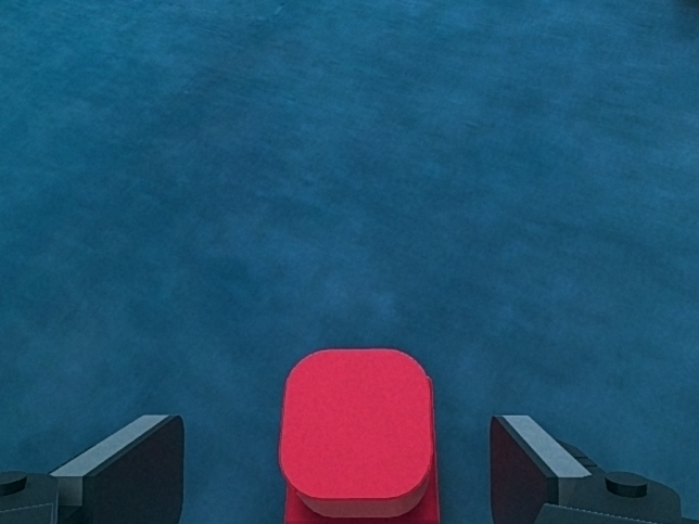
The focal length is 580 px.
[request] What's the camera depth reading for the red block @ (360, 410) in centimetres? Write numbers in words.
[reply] eleven centimetres
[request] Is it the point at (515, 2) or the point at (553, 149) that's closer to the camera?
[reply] the point at (553, 149)
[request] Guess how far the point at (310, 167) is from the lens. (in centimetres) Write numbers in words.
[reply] twenty-two centimetres
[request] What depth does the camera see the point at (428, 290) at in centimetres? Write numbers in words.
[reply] nineteen centimetres
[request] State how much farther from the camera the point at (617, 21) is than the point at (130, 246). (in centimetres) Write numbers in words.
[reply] four centimetres
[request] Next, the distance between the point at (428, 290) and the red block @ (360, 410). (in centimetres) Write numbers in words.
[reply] eight centimetres
